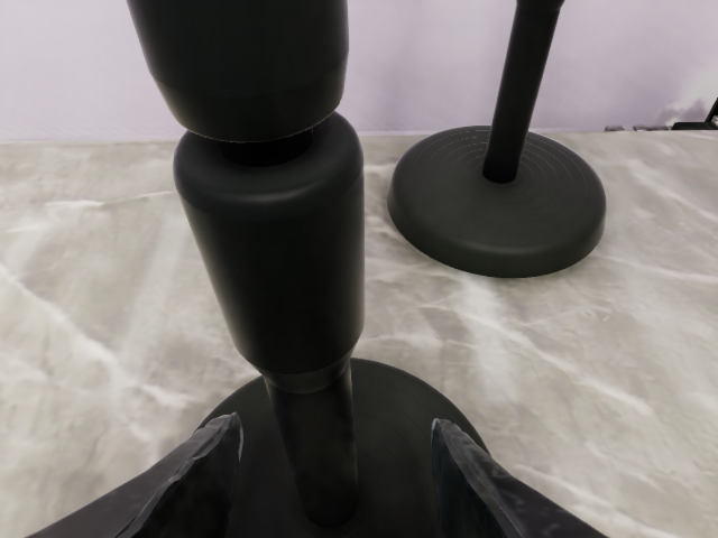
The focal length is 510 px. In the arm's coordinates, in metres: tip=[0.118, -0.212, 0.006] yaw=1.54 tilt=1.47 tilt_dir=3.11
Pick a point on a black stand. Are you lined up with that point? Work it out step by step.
Black stand: pixel (462, 209)
Going straight down, the gripper lands at: (338, 467)
Error right in the image ≈ 0.059 m
Error up in the image ≈ 0.125 m
Image right, in the arm's axes = (cos(yaw), sin(yaw)) = (cos(1.54), sin(1.54)) = (0.031, 1.000)
Image up, in the arm's axes = (-sin(yaw), cos(yaw)) = (-1.000, 0.031)
Move = error right × image right + error up × image up = 0.059 × (0.031, 1.000) + 0.125 × (-1.000, 0.031) = (-0.123, 0.063) m
Target = tip + move = (0.118, -0.212) + (-0.123, 0.063) = (-0.005, -0.149) m
Length of the move = √((-0.123)² + 0.063²) = 0.138 m
Lined up (within 0.02 m)? 0.138 ≥ 0.02, so no
